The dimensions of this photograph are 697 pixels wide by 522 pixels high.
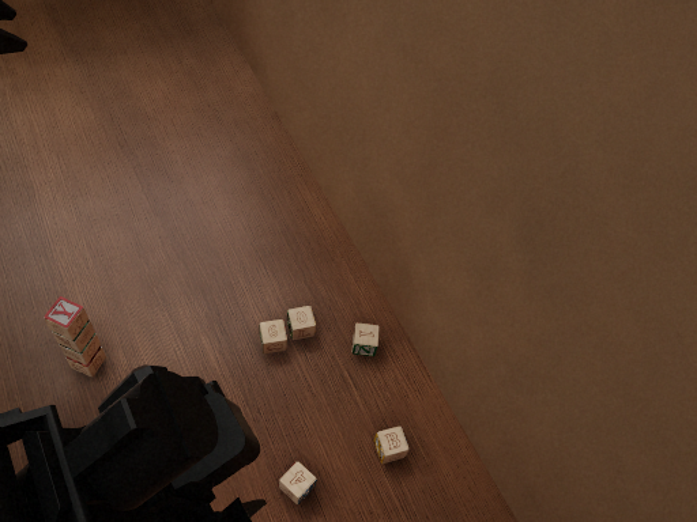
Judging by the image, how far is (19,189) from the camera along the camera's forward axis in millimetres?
1005

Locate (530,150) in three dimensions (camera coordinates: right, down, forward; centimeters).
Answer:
(14.0, -8.6, 56.8)

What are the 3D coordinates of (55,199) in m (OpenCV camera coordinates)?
(-0.399, -0.084, 1.002)

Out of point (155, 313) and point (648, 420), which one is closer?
point (648, 420)

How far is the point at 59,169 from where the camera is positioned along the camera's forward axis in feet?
3.377

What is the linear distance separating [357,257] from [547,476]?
39.4 centimetres

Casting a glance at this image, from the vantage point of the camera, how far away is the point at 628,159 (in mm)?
476

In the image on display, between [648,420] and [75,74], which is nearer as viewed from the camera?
[648,420]

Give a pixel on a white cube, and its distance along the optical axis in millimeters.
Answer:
(271,337), 890 millimeters

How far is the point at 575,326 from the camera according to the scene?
0.595m

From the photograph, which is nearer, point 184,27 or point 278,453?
point 278,453

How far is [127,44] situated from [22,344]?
532 mm

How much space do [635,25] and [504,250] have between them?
259 millimetres

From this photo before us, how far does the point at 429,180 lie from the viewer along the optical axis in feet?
2.429

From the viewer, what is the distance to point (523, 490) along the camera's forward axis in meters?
0.789

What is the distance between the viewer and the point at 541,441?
715 millimetres

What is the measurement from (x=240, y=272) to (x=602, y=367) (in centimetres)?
52.2

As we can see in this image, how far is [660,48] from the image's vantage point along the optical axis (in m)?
0.421
